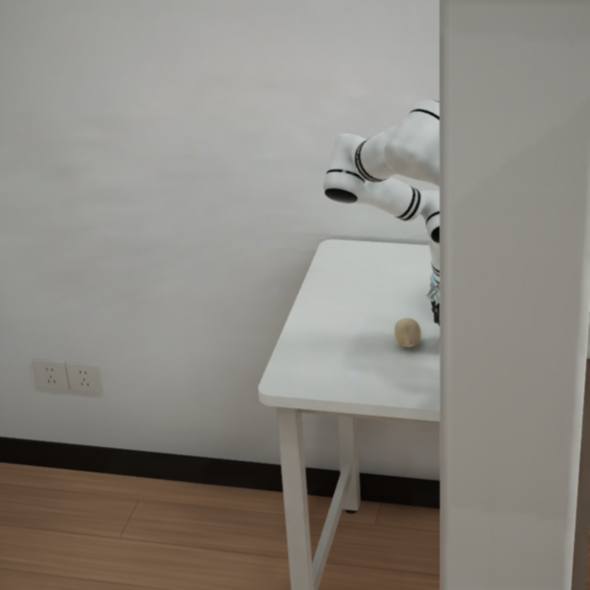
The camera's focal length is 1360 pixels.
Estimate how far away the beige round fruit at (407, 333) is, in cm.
272.0
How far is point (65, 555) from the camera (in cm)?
329.7
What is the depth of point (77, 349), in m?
3.374
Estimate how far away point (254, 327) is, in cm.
321.7
